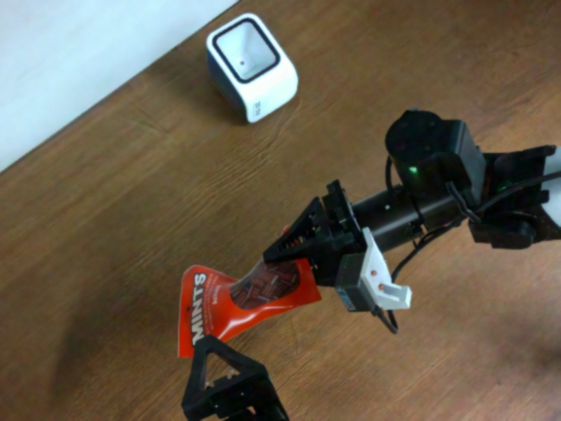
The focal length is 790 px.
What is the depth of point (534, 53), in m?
1.150
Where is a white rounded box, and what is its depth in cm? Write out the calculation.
Position in the image: (263, 75)
Opposite edges: (220, 27), (276, 108)
Apparent size = sqrt((276 - 220)**2 + (108 - 27)**2) = 98 px
Real size ~ 13.8 cm
Depth = focal length * real size / apparent size = 790 * 13.8 / 98 = 111.2 cm
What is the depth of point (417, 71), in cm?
115.0
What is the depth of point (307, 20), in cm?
120.9
